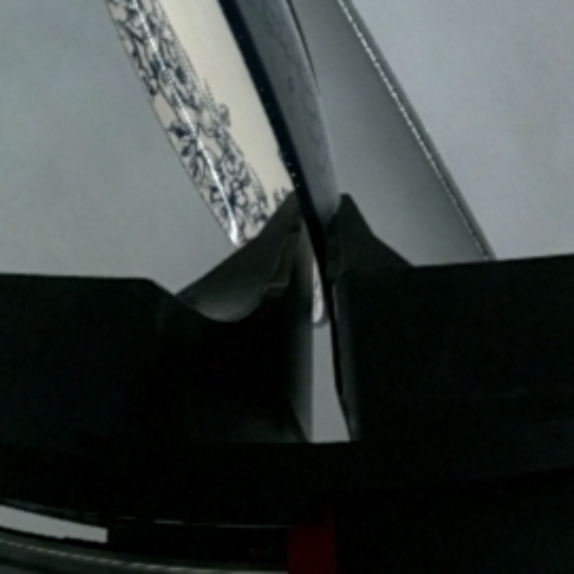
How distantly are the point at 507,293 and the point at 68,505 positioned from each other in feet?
0.101

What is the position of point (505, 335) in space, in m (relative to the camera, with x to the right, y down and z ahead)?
(0.014, 0.003, 0.035)

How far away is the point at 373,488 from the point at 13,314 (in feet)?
0.088

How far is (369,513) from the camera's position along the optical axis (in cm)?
3.3

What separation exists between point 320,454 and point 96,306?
0.059 feet

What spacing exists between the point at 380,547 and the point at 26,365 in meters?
0.025

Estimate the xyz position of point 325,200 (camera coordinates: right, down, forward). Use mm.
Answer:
(8, -18, 119)

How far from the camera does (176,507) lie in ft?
0.108

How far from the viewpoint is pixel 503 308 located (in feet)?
0.119

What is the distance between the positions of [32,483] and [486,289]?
3.2cm

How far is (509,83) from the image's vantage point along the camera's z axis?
46.5 centimetres

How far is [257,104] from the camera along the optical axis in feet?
0.542

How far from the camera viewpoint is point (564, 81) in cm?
39.9

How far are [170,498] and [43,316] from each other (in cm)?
1.6

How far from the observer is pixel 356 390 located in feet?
0.116

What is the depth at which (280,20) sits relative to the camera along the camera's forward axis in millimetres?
101

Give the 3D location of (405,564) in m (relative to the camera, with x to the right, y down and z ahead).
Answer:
(0.006, 0.016, 0.031)

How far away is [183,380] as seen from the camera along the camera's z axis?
4.5 cm
